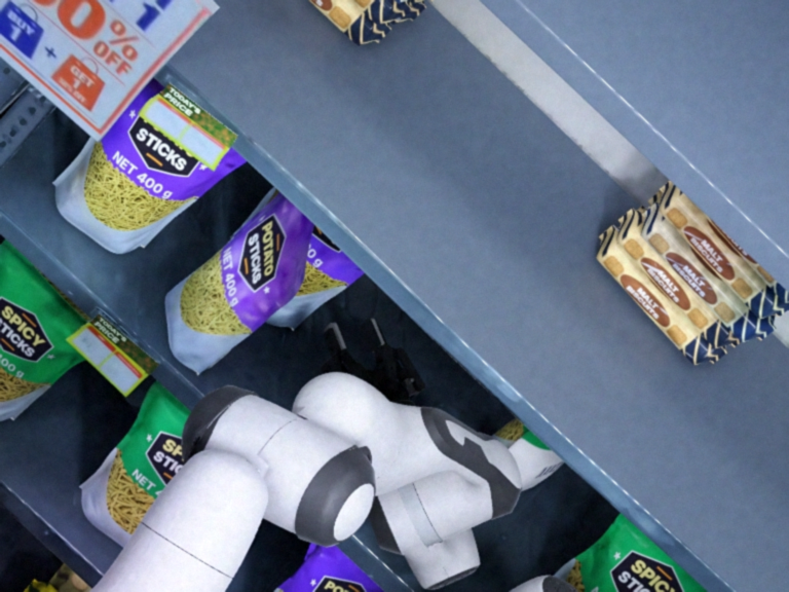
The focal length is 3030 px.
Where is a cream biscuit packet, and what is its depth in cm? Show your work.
Pixel: (725, 260)
Edge pixels: (662, 194), (779, 316)
Span in pixels = √((779 − 662)² + (316 − 194)²) = 169 px
Actual span ≈ 19.9 cm
Distance from the camera = focal length × actual span ÷ span in pixels = 3030 × 19.9 ÷ 169 = 356.8 cm
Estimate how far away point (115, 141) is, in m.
3.61
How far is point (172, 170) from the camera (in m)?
3.61
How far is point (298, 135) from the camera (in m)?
3.46
